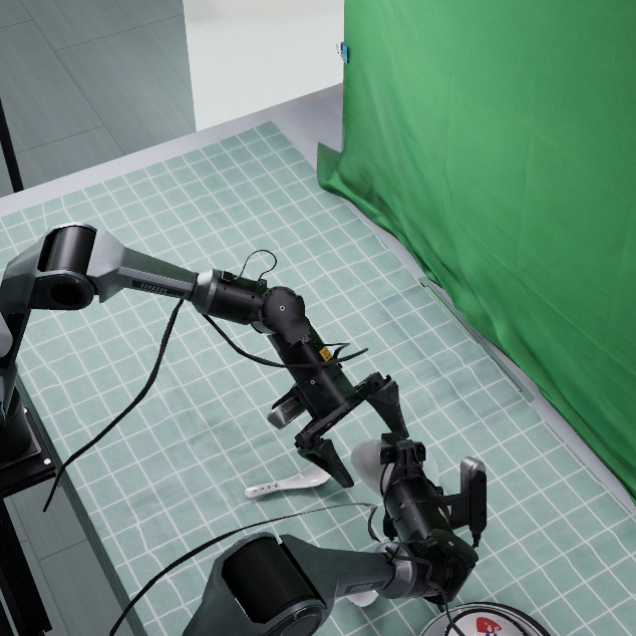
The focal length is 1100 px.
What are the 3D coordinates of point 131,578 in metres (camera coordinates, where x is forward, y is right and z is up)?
(1.433, -0.243, -0.340)

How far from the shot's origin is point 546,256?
59.25 inches

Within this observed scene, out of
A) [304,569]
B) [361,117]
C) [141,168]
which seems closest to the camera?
[304,569]

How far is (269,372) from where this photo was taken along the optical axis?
167.1 centimetres

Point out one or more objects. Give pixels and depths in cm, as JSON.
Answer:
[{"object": "white spoon", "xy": [314, 471], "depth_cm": 153.8}, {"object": "white plate", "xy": [529, 620], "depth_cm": 136.5}]

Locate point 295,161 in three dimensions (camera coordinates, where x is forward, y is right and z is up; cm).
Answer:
(201.6, -4.1, 28.9)

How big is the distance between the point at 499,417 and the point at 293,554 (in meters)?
0.664

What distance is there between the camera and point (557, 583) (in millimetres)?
1426

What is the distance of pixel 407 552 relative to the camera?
1.104m

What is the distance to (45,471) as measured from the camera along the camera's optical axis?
5.125 feet

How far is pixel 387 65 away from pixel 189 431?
637mm

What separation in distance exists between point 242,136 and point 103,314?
1.638 feet

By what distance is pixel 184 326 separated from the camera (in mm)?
1736

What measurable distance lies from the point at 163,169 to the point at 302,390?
782 mm

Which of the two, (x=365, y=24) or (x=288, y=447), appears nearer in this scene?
(x=288, y=447)

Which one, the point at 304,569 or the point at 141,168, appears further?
the point at 141,168

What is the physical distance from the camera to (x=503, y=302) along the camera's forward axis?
1.650m

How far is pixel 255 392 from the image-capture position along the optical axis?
1.644 metres
